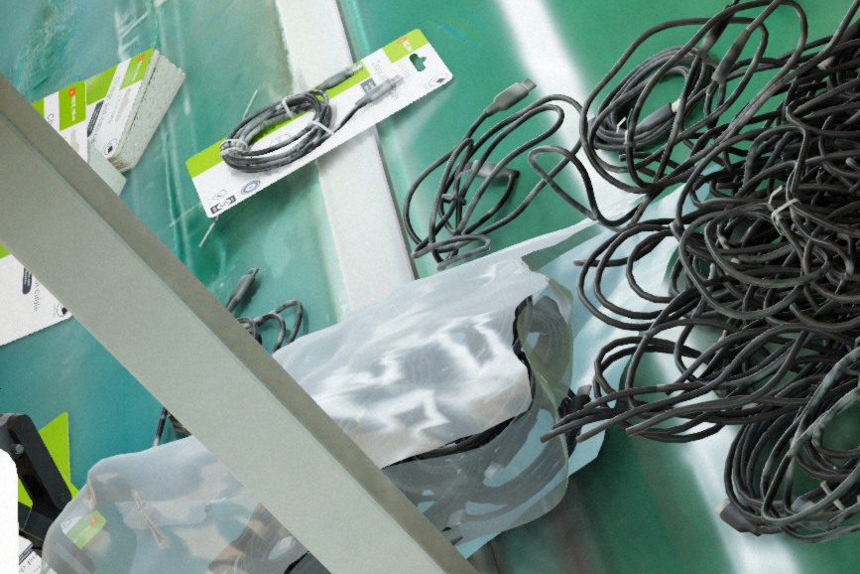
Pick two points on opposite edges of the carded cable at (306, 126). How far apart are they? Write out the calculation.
Actual size ≈ 18.2 cm
Edges: (200, 197), (430, 44)
Apparent size = √((430 - 200)² + (197 - 44)²) = 276 px
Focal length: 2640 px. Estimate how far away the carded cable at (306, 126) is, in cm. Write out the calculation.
Distance = focal length · actual size / apparent size = 2640 · 18.2 / 276 = 174.1 cm
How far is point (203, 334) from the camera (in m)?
1.120
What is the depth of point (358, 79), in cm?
174.4
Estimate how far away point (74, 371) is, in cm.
171.5
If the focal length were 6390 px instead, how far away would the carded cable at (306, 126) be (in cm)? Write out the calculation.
Distance = focal length · actual size / apparent size = 6390 · 18.2 / 276 = 421.4 cm
